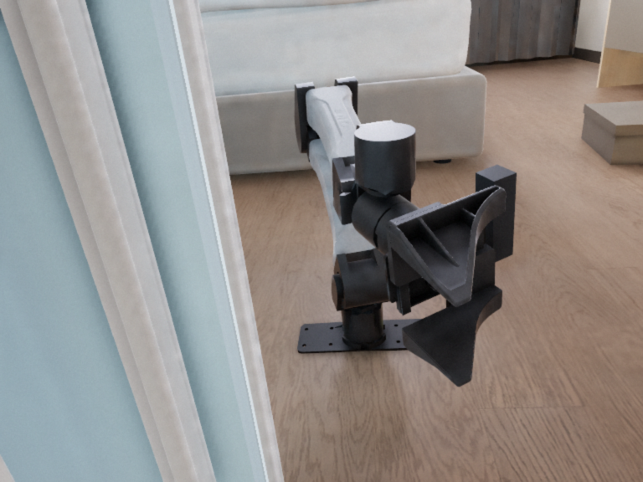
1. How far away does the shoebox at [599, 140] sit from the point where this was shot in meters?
1.39 meters
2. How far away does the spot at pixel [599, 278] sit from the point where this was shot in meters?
0.81 meters
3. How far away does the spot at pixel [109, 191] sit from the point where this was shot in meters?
0.16 meters
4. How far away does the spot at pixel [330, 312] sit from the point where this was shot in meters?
0.79 meters
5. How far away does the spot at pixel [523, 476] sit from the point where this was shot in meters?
0.49 meters
